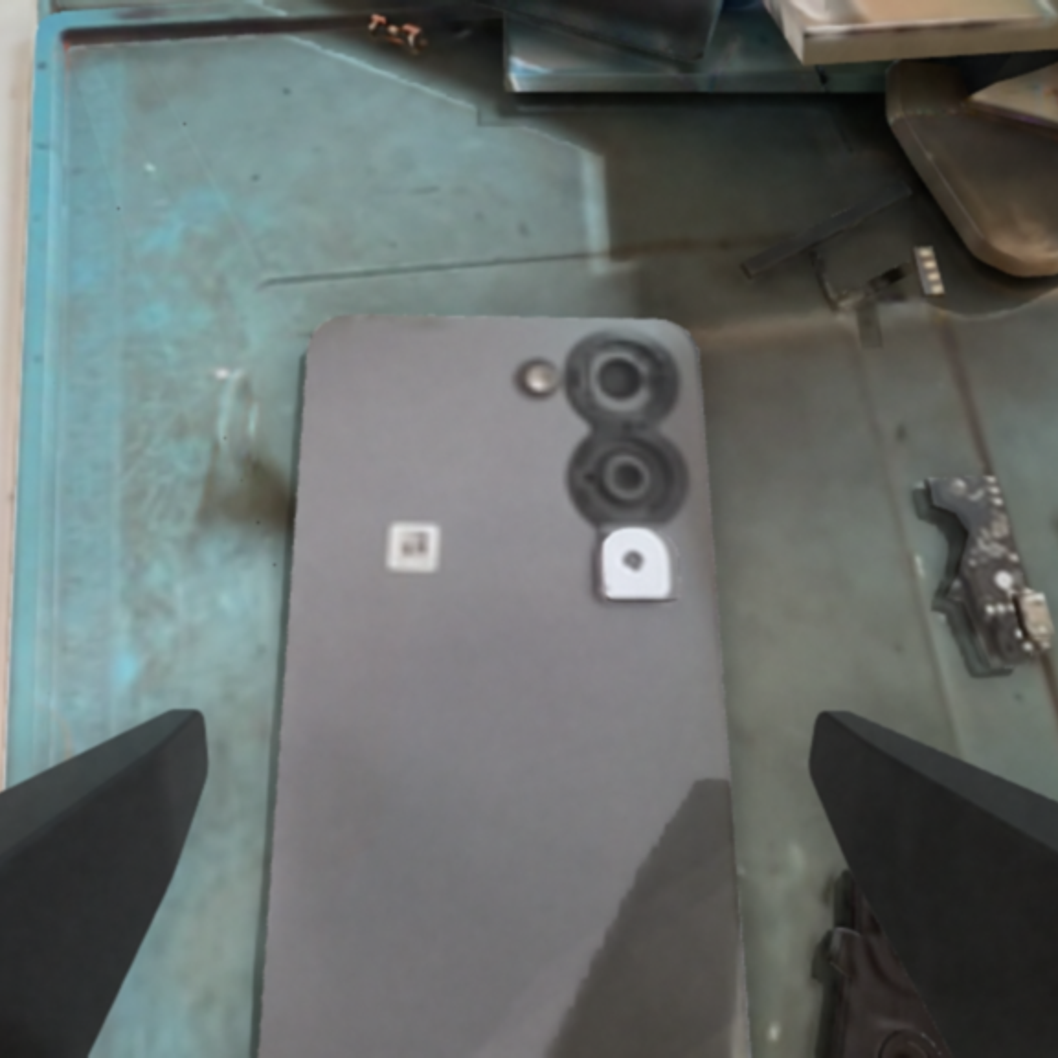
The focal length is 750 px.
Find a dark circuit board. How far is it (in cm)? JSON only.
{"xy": [990, 596], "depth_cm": 13.2}
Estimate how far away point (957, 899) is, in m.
0.08
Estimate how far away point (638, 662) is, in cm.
12.6
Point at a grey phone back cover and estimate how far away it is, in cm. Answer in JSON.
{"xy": [458, 540], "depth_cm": 13.0}
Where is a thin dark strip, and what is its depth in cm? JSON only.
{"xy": [803, 239], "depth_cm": 14.9}
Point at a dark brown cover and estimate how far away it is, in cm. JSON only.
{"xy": [1057, 206], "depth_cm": 14.6}
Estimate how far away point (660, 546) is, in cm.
13.0
